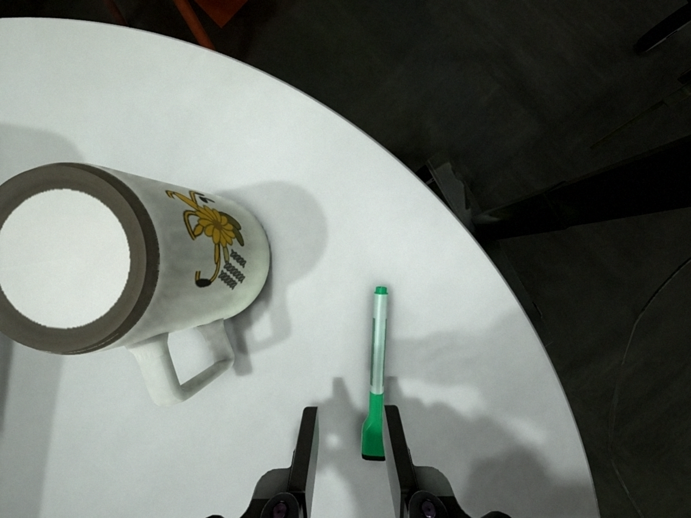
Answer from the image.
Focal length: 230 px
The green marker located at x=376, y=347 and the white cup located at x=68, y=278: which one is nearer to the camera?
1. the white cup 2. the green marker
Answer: 1.
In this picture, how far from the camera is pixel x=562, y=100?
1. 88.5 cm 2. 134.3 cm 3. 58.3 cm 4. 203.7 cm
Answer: 1.
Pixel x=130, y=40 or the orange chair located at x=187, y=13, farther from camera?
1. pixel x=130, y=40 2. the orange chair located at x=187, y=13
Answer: 2.
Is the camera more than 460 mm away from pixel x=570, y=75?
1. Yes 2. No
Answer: 1.
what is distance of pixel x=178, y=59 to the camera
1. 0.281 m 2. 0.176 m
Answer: 2.
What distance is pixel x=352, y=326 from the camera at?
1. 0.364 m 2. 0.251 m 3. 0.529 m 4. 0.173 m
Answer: 4.
